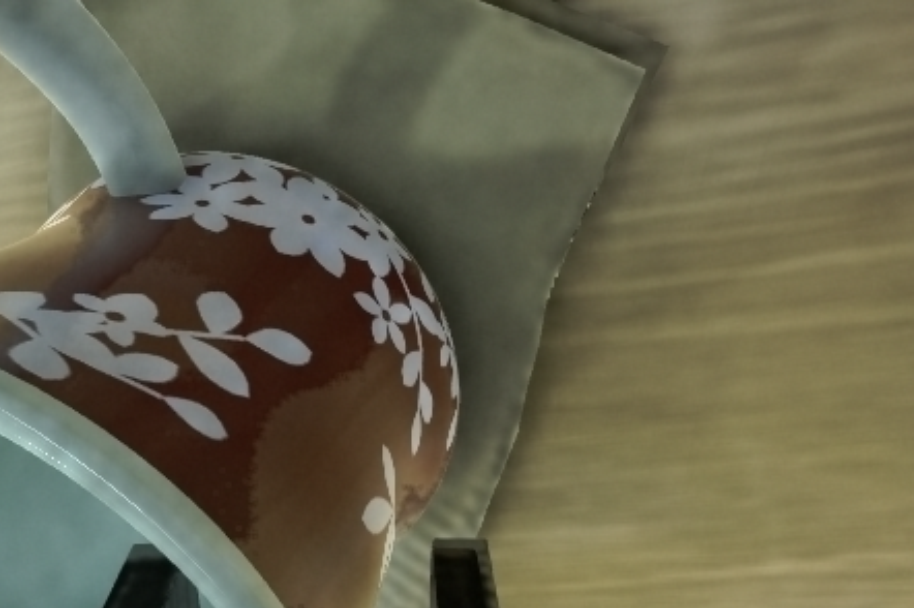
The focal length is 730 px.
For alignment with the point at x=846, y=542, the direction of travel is right.
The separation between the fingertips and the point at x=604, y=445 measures 3 inches.
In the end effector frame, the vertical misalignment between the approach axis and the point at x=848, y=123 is 2 inches up.
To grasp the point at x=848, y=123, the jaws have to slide right.
